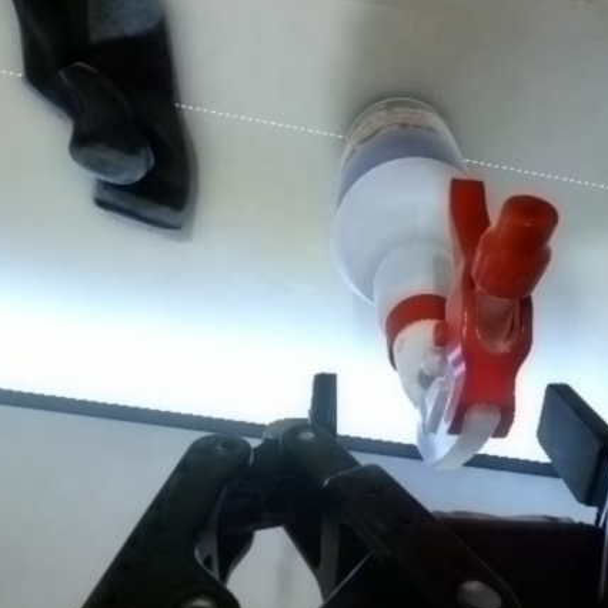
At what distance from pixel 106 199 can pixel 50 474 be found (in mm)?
253

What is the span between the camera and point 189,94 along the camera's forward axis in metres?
0.40

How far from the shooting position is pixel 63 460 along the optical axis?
0.48 m

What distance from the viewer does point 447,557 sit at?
7.1cm

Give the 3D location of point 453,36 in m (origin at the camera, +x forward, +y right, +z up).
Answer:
(0.355, 0.107, 0.175)

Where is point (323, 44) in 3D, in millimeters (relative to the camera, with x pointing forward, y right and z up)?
(369, 20, 171)

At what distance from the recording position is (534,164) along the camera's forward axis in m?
0.39

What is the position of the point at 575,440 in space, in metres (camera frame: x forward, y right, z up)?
(0.129, 0.079, -0.040)

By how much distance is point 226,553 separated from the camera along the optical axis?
109 millimetres

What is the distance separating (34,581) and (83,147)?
325mm

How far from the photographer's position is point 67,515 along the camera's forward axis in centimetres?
43.1

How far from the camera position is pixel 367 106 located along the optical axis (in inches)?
15.16

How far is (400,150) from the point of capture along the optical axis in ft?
0.89

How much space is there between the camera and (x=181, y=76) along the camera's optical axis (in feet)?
1.29
